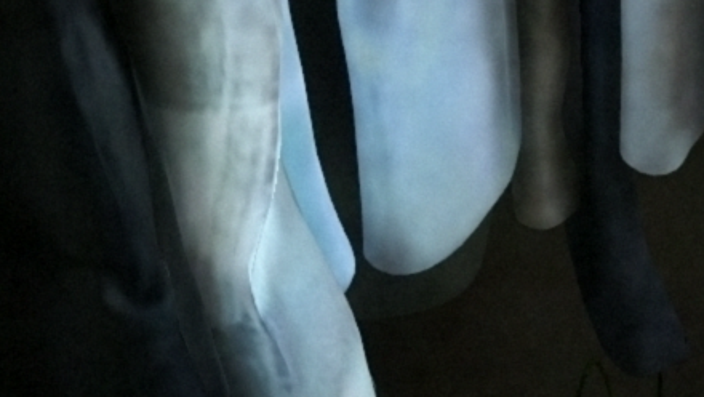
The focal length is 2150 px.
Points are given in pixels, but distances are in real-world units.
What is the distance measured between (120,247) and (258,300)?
0.104 ft

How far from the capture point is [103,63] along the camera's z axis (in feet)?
1.334

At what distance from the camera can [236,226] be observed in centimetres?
41.9

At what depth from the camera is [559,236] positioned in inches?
48.27

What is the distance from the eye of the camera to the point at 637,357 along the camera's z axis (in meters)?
0.661

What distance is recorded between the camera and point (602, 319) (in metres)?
0.662

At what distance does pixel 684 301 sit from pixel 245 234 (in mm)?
871

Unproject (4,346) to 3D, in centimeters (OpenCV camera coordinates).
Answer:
(-7.2, 3.1, 44.7)

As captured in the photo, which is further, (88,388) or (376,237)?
(376,237)

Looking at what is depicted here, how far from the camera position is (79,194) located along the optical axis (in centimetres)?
40.8

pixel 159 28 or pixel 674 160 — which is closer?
pixel 159 28

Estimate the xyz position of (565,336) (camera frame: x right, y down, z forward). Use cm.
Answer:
(12.6, 8.1, 126.2)

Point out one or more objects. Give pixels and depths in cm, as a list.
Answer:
- light blue shirt [421,104]: 56.6 cm
- brownish shirt [546,204]: 64.1 cm
- light grey shirt [660,29]: 58.6 cm

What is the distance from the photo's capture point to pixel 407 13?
1.781ft

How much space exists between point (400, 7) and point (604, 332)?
16.6 centimetres

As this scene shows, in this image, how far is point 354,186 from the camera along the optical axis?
603 mm

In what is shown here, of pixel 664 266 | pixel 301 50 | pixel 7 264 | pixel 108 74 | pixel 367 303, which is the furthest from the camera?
pixel 664 266

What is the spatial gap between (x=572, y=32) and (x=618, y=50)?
0.239 feet
